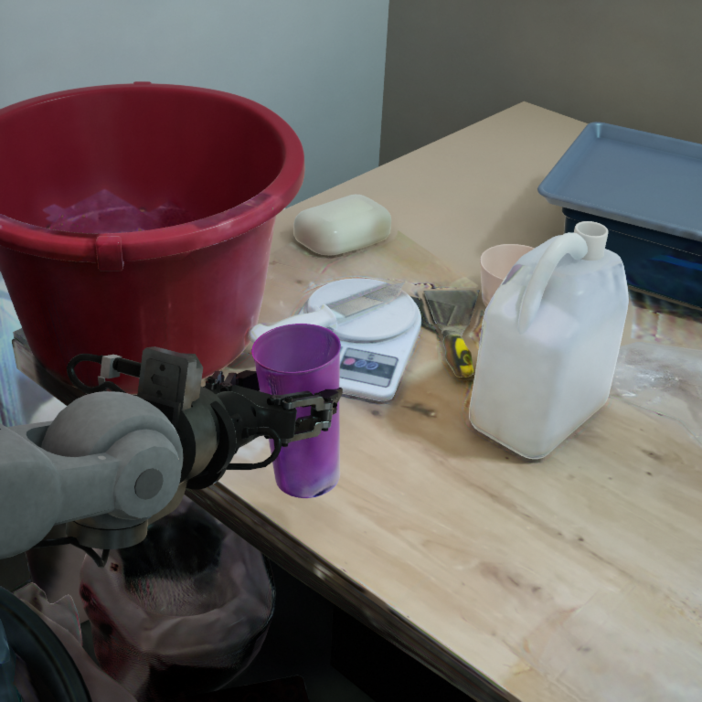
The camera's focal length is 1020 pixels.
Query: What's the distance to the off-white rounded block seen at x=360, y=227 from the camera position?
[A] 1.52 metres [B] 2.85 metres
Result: A
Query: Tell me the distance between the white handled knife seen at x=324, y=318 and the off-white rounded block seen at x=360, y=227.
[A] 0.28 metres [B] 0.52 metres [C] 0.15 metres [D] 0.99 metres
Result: A
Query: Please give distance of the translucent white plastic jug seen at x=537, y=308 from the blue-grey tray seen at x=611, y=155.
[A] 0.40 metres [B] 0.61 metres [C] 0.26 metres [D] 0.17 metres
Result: B
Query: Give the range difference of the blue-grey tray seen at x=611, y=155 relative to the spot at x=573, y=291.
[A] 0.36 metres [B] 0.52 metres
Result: B
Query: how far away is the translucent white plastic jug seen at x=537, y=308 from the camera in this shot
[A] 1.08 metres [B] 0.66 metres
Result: A
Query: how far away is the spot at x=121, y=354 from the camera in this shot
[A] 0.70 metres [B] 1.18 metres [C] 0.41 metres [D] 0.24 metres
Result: B
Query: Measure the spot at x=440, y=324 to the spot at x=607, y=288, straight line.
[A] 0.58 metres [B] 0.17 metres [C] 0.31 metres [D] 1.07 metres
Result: C
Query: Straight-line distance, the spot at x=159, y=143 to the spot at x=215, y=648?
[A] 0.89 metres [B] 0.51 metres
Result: A
